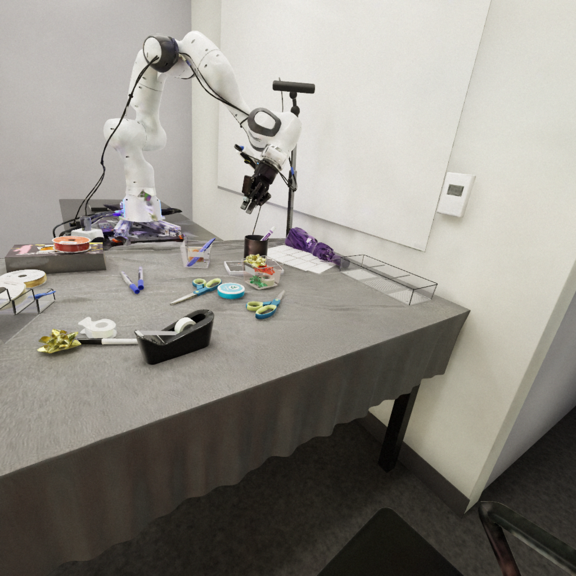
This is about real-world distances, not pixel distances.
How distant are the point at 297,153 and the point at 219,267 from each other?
2.689ft

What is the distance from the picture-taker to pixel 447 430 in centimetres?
114.7

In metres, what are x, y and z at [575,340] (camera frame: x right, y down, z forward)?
(1.038, 0.190, 1.181)

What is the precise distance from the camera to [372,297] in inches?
40.97

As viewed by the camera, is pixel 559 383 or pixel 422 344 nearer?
pixel 422 344

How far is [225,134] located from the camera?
7.502ft

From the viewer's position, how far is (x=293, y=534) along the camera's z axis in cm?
104.4

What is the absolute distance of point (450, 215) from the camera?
1019 millimetres

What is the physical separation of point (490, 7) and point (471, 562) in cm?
160.9

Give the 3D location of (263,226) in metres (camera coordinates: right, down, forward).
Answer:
(-0.151, -0.377, 2.022)

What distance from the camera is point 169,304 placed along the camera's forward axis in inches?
33.98

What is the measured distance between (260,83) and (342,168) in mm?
874

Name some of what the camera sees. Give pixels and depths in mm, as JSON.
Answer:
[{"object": "black glove box", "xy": [31, 252], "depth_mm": 960}, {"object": "purple umbrella", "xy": [293, 238], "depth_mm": 1461}, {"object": "clear bin", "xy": [189, 255], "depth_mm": 1098}, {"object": "white label sheets", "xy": [302, 257], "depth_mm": 1364}, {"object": "red ribbon spool", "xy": [63, 242], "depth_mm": 983}, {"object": "black tape dispenser", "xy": [169, 341], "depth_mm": 629}]

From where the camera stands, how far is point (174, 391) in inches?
22.11

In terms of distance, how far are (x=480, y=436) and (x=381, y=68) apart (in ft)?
4.261

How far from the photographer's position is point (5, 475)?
40.2 cm

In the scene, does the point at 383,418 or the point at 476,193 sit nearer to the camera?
the point at 476,193

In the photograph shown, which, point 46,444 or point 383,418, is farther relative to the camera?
point 383,418
